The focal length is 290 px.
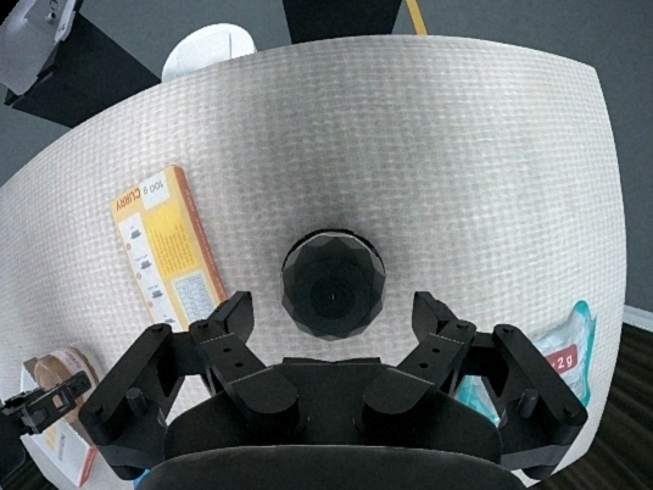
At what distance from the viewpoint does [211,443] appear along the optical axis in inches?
1.94

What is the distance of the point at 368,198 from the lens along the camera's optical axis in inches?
9.18

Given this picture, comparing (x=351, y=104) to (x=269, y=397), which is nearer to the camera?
(x=269, y=397)

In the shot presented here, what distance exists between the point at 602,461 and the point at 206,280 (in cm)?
81.6

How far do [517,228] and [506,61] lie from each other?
18.3 cm

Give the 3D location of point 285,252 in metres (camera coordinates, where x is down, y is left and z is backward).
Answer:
(0.006, 0.034, -0.237)

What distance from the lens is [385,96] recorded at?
22.8 cm

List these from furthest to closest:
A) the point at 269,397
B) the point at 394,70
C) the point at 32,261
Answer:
the point at 32,261, the point at 394,70, the point at 269,397

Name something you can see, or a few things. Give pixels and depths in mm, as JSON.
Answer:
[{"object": "black faceted container", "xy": [317, 298], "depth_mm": 163}]

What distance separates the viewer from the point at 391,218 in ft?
0.77

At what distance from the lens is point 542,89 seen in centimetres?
22.1

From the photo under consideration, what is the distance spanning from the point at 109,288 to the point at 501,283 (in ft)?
1.30

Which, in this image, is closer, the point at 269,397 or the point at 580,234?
the point at 269,397

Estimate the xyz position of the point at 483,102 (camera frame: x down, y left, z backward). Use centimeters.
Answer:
(-13.9, -14.7, -22.5)

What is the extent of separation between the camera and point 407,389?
5.7 cm

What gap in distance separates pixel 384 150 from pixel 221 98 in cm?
15.7

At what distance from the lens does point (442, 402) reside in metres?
0.06

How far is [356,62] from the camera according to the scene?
0.745ft
